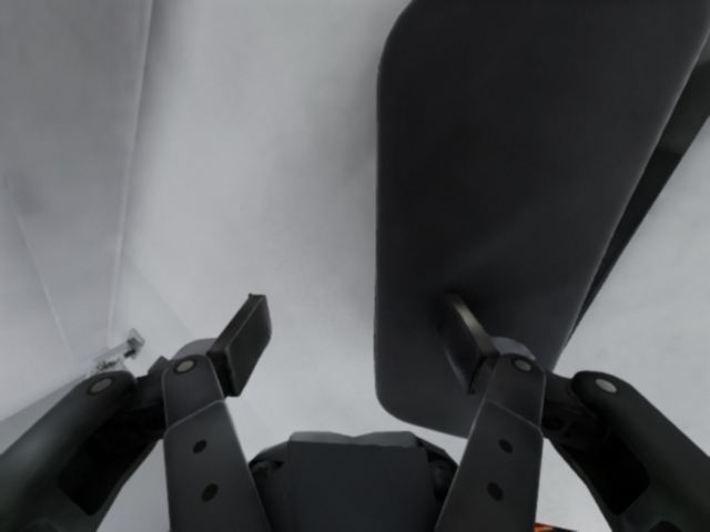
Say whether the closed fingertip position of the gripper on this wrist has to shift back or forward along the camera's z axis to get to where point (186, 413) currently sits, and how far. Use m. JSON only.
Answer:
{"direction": "back", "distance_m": 0.070}

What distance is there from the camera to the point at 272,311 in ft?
1.001

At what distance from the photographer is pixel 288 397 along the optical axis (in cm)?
38.9

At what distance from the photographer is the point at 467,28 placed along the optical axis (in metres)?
0.070

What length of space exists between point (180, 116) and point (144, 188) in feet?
0.505

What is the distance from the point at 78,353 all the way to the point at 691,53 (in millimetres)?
1407

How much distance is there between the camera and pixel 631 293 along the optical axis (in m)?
0.130

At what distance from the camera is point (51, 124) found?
0.747 feet

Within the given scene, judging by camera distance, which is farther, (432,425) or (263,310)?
(432,425)

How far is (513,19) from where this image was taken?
67 millimetres

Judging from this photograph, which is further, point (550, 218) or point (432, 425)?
point (432, 425)

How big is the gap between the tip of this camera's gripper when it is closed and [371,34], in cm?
15.4

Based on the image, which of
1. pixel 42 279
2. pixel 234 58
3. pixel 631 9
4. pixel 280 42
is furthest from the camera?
pixel 42 279

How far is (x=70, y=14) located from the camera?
0.582 feet

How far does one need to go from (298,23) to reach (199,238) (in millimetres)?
268

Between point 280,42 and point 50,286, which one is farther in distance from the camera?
point 50,286

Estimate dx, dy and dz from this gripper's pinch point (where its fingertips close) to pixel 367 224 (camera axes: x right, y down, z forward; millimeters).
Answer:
(11, -51, 63)

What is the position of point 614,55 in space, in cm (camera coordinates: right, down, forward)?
(7.3, -5.9, 6.5)

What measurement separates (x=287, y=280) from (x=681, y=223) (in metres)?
0.282

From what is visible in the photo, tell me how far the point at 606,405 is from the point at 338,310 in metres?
0.205

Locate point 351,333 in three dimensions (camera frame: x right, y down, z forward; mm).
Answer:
(-4, 73, 251)

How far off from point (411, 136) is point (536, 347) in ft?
0.366

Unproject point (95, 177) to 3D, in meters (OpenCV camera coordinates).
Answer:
(-0.342, -0.116, 0.305)

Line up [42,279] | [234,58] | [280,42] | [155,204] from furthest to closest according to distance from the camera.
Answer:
[42,279], [155,204], [234,58], [280,42]

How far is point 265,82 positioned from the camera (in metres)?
0.178

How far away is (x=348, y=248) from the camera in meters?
0.207

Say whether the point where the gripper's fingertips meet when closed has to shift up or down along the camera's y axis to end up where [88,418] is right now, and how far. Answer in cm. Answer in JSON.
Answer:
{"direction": "down", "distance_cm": 1.9}
